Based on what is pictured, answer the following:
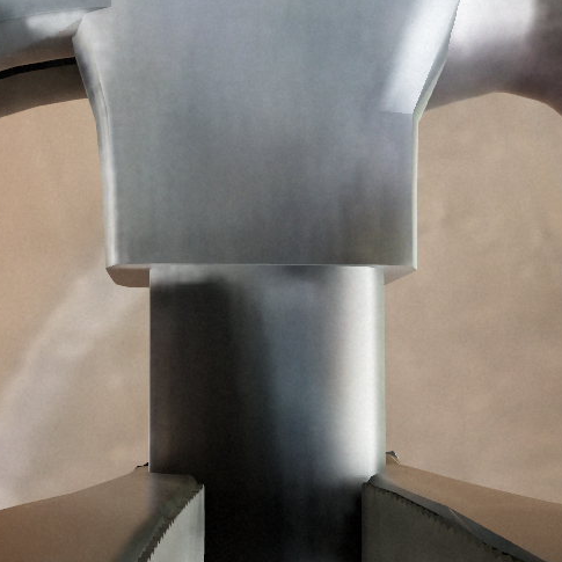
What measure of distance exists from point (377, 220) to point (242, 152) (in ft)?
0.04

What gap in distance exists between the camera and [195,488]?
6.7 centimetres

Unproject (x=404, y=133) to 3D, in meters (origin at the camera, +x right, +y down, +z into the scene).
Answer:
(0.010, -0.011, 0.075)

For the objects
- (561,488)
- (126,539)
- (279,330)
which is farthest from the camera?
(561,488)

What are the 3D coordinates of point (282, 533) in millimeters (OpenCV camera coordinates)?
(0, 19, 71)

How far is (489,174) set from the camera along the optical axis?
0.20m

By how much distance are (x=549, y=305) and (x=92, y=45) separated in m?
0.14

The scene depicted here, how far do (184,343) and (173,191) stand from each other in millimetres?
12

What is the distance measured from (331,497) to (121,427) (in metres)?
0.13

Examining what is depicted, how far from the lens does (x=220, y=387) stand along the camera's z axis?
7.1 centimetres

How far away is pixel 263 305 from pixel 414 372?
4.78 inches

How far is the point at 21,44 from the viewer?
0.242 feet

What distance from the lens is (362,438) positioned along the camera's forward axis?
7.3cm

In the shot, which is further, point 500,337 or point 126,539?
point 500,337

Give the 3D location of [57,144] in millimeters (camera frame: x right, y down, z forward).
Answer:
(-49, -30, 204)

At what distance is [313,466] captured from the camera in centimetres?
7.2

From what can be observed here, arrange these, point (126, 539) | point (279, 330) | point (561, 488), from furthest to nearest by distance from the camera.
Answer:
point (561, 488) > point (279, 330) > point (126, 539)

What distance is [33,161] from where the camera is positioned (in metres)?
0.20

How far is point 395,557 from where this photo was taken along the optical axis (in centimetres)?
6.2

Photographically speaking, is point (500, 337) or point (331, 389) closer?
point (331, 389)

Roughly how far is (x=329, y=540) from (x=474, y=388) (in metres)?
0.12

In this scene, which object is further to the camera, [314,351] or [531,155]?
[531,155]

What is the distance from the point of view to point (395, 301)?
0.631ft
